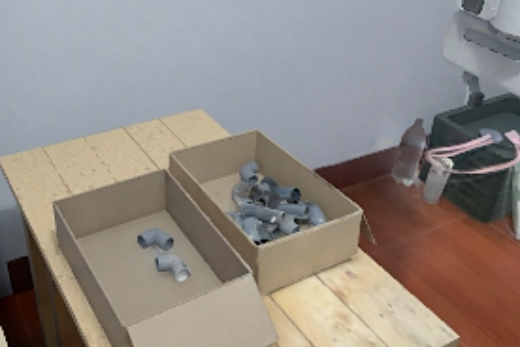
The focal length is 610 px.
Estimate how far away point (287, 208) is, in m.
1.071
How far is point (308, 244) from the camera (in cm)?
95.4
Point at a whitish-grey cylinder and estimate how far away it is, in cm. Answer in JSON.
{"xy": [439, 172], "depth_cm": 205.0}
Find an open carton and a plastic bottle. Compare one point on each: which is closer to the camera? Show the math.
Open carton: pixel (108, 270), depth ≈ 98.0 cm
Plastic bottle: pixel (411, 148), depth ≈ 215.2 cm
Compare the depths: 98.0 < 215.2
Closer: open carton
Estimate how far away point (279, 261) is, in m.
0.938
